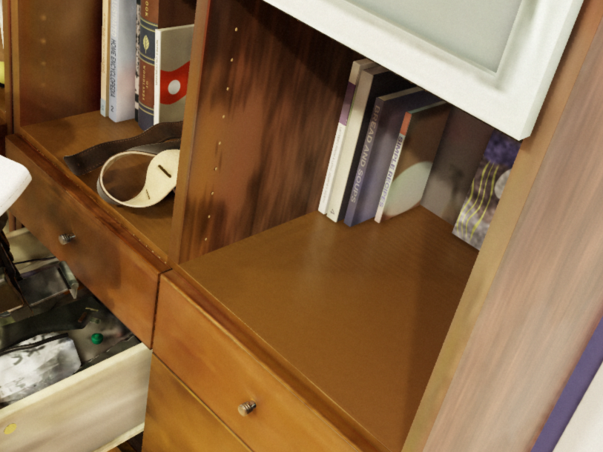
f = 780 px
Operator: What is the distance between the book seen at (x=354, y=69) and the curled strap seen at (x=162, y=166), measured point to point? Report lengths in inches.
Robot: 10.2
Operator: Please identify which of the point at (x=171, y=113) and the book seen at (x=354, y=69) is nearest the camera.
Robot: book seen at (x=354, y=69)
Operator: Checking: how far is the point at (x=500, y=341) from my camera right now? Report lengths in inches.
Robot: 27.1
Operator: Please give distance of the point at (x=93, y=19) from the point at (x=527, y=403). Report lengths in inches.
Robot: 29.7
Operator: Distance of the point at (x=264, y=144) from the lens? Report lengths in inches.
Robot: 35.1
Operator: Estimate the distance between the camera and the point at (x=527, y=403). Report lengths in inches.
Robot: 36.1
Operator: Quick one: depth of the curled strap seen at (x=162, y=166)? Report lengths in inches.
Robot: 37.1
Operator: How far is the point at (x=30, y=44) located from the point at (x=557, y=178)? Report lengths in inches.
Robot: 28.9
